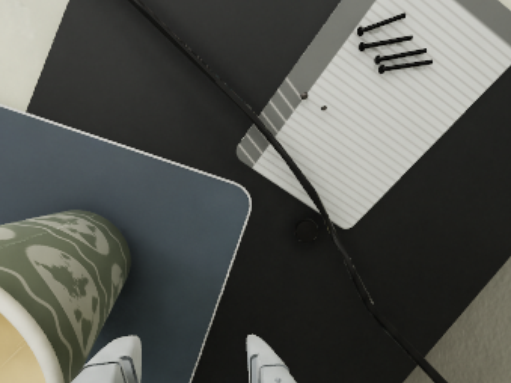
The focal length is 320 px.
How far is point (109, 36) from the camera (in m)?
0.157
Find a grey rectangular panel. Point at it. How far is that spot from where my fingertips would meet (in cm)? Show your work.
Where the fingertips would meet: pixel (182, 342), depth: about 8.0 cm
Grey rectangular panel: pixel (415, 106), depth: about 16.3 cm
Forward = object depth - fingertip depth = 16.3 - 8.0 = 8.3 cm
Right of the fingertips: about 10.5 cm
Down from the fingertips: about -8.9 cm
Distance = sqrt(forward^2 + right^2 + down^2) = sqrt(8.3^2 + 10.5^2 + (-8.9)^2) = 16.1 cm
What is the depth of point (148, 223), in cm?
18.0
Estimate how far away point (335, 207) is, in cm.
17.7
